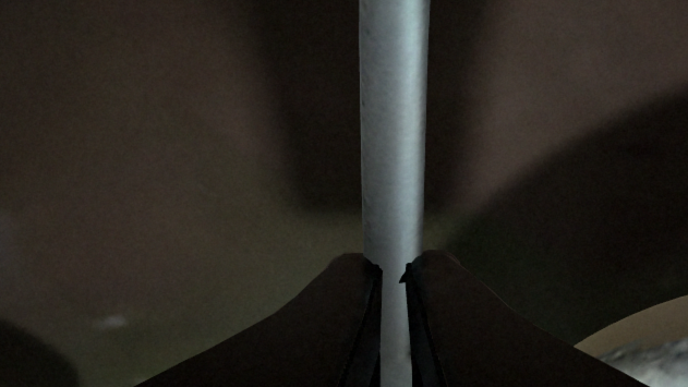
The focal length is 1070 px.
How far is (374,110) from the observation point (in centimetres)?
11.0

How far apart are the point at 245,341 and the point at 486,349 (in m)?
0.020

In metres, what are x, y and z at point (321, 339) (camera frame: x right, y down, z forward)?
(-0.002, 0.012, 0.088)

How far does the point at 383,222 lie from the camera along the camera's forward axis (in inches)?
4.69

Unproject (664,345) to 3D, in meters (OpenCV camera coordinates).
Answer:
(0.055, 0.026, 0.181)

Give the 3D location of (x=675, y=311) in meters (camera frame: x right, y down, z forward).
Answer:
(0.060, 0.021, 0.191)

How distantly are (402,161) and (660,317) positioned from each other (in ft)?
0.317

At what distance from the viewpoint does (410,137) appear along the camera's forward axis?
0.112 meters

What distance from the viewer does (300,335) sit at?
0.090m

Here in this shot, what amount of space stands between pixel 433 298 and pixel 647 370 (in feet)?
0.291

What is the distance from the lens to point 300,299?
0.103m

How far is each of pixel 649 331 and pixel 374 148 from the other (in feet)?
0.312

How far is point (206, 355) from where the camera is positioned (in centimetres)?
8.4

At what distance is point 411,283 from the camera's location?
4.47 inches

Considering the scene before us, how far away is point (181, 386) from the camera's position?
0.077 meters

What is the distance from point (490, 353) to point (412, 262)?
0.130 ft

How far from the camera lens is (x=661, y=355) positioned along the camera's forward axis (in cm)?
17.9
